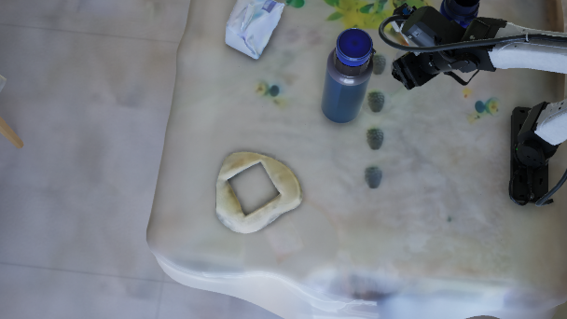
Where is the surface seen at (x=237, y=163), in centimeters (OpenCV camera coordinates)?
(-9.3, 0.8, 144.0)

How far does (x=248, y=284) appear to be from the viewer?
1418 mm

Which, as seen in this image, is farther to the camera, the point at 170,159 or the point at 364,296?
the point at 170,159

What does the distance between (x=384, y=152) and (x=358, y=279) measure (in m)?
0.27

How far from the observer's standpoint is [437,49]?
1161 mm

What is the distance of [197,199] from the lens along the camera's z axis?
142.7 centimetres

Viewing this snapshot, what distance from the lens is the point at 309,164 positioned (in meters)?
1.45

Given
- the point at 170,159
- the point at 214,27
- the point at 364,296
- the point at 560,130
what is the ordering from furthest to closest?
the point at 214,27, the point at 170,159, the point at 364,296, the point at 560,130

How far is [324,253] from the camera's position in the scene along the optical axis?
139.6 cm

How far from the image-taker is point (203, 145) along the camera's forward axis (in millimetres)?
1464

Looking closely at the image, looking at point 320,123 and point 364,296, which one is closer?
point 364,296

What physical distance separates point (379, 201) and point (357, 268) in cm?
14.3

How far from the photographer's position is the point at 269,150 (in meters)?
1.46

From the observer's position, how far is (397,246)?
55.19 inches

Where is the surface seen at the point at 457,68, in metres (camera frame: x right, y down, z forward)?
(0.292, -0.153, 1.210)

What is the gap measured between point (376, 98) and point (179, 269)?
534 mm

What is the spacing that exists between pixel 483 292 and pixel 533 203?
0.687ft

